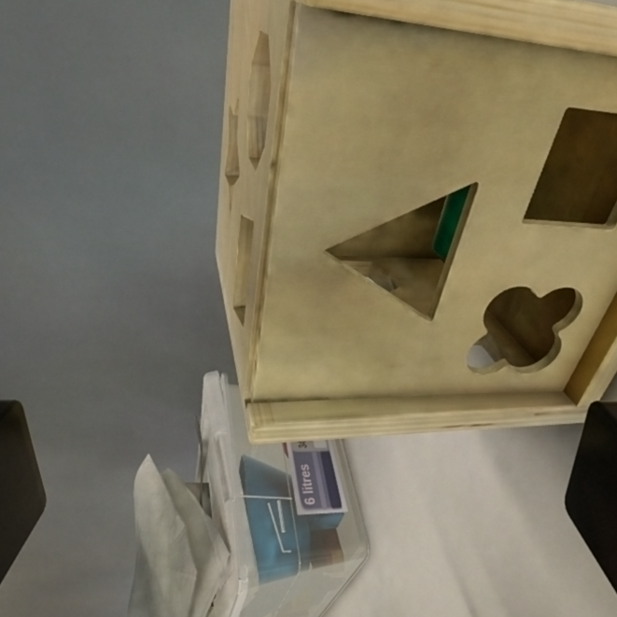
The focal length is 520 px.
Out of the clear plastic box located at (x=292, y=487) and the folded sheet located at (x=168, y=525), closest to the camera is the clear plastic box.
Looking at the surface at (x=559, y=211) and the shape sorter sliding lid located at (x=488, y=108), what sits nearer the lens is the shape sorter sliding lid located at (x=488, y=108).
The 3D distance between the clear plastic box located at (x=292, y=487) and the folded sheet located at (x=168, y=525) comes to 16.7 cm.
In the depth comparison of the surface at (x=501, y=277) and the surface at (x=430, y=273), the closer one is the surface at (x=501, y=277).
The scene depth at the surface at (x=276, y=269) is 15.7 cm.
The surface at (x=343, y=190) appears at a camera distance of 14.7 cm.
Measured from the camera, the surface at (x=259, y=23) is 16.0 cm away.
The depth of the surface at (x=548, y=560) is 23.7 cm.
